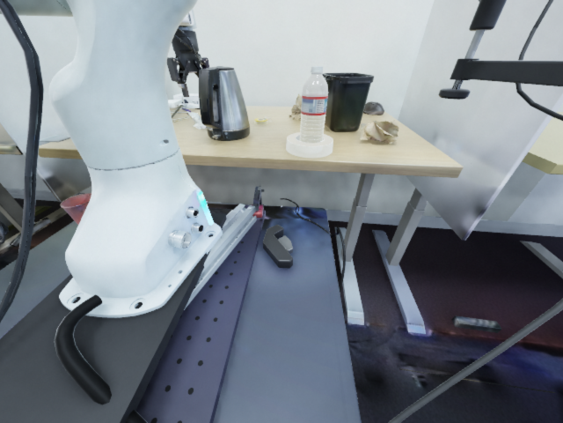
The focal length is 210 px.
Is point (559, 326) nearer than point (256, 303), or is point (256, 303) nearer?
point (256, 303)

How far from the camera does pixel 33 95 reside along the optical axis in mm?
180

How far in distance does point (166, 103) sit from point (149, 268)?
0.20 metres

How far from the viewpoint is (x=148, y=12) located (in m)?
0.19

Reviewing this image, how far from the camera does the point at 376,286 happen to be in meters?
1.18

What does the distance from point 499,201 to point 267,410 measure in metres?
1.92

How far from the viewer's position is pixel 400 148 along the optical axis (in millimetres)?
600

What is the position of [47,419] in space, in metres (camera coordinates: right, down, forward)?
(-0.192, 0.170, 0.171)

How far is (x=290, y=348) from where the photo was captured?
0.27 m

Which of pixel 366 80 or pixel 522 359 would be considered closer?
pixel 366 80

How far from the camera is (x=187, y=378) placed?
0.23 meters

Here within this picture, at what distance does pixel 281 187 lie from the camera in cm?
154.4

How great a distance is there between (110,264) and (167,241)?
0.06 meters

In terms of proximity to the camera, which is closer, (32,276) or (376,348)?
(32,276)

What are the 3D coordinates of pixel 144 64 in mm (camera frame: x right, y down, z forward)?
(-137, -147, 210)

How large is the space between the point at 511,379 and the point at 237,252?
1245mm

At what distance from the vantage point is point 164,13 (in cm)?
19.6

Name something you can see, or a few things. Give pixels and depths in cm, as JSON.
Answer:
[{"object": "water bottle", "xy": [317, 100], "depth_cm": 49.5}, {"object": "large white ring", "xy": [309, 152], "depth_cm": 53.3}]
